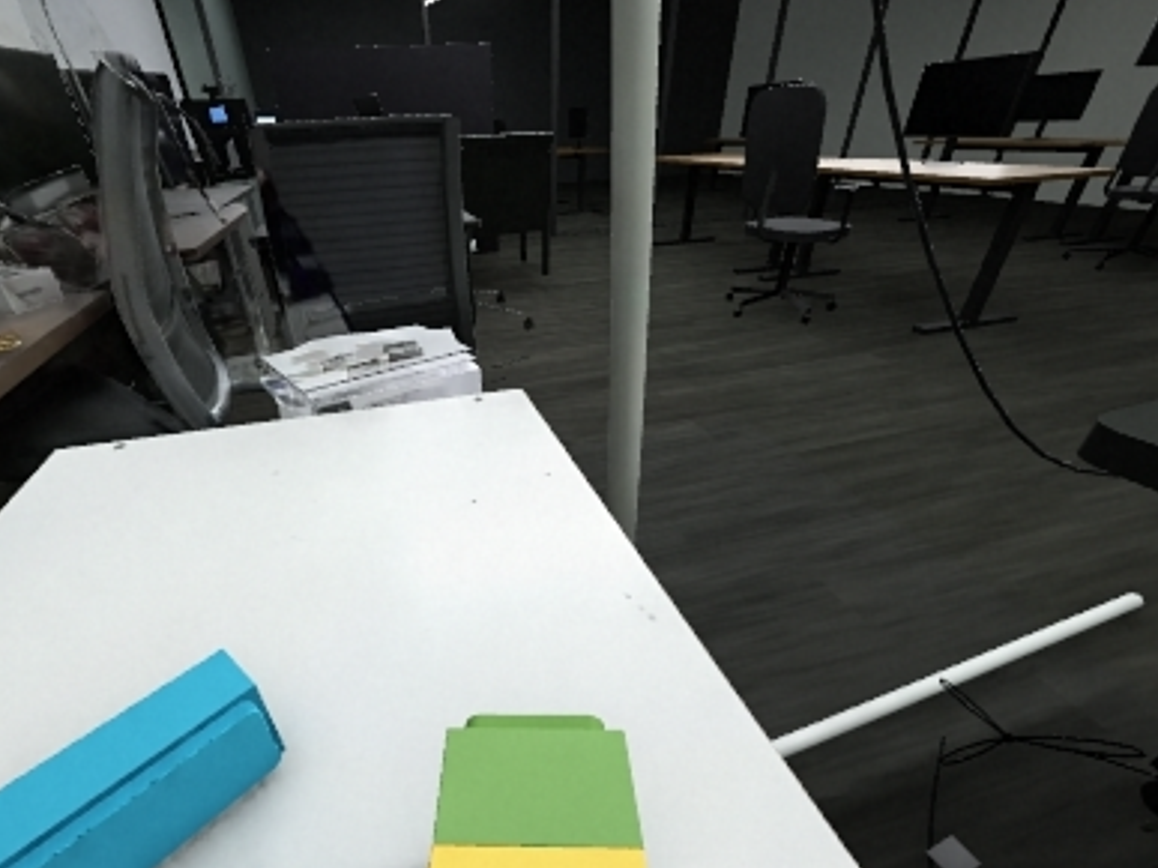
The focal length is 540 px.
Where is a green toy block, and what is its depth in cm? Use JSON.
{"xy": [546, 785], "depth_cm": 8.8}
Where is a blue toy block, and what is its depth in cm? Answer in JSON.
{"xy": [85, 794], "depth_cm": 12.1}
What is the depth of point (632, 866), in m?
0.078
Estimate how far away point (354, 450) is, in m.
0.315
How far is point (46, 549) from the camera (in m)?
0.248
